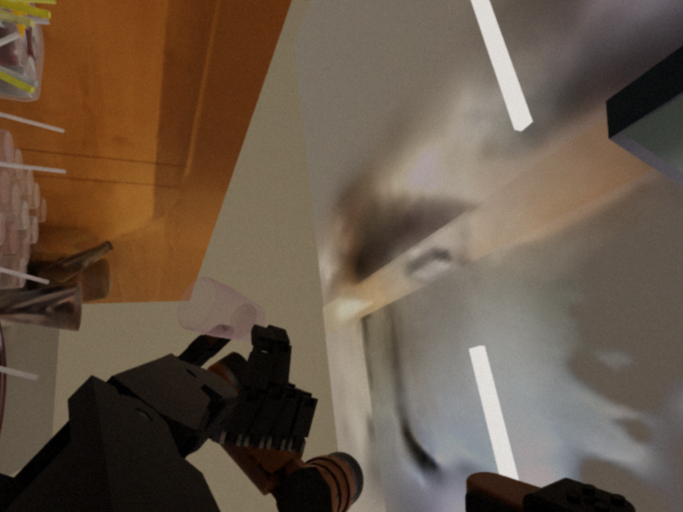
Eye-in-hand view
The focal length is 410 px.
Question: How far does the drinking glass near 208,308 lie from the point of view of this shot?
Answer: Depth: 20.3 inches.

Question: How wide do my fingers need to spread to hold the drinking glass near 208,308?
Answer: Looks like 2.3 inches.

Question: Let me know the length of the drinking glass near 208,308.
Answer: 3.5 inches.

Question: Say the depth of the metal tumbler near 11,307.
Answer: 34.5 inches or so.

